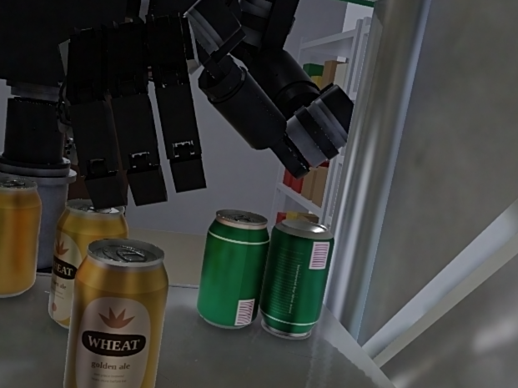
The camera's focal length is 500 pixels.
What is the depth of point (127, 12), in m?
1.010
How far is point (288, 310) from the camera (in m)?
0.508
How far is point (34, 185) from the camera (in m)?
0.530
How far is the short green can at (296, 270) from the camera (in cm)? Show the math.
Real size ≈ 12.4 cm
Edge pixels: (283, 337), (306, 221)
Size in pixels = √((306 - 283)² + (337 - 221)²) = 118 px
Depth = focal length · real size / size in pixels = 500 · 12.4 / 118 = 52.5 cm
